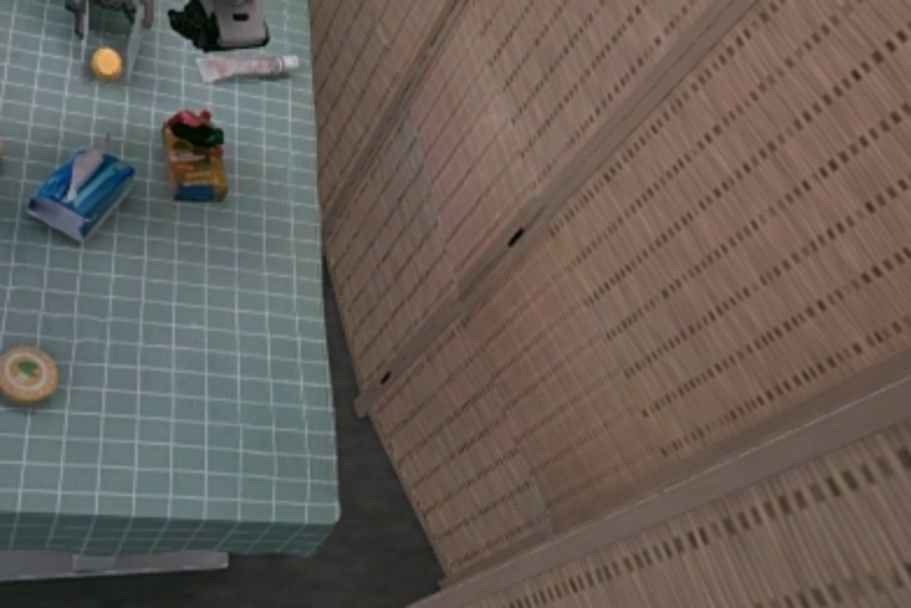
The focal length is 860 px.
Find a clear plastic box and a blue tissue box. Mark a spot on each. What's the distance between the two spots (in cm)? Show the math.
Clear plastic box: at (138, 17), depth ≈ 141.3 cm
Blue tissue box: at (113, 189), depth ≈ 129.2 cm
Gap across the image ≈ 31.2 cm
Depth gap = 141.3 - 129.2 = 12.1 cm
Total distance = √(gap across the image² + depth gap²) = √(31.2² + 12.1²) = 33.5 cm
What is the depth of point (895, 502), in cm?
56.2
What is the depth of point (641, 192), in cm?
128.1
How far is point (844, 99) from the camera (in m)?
1.005
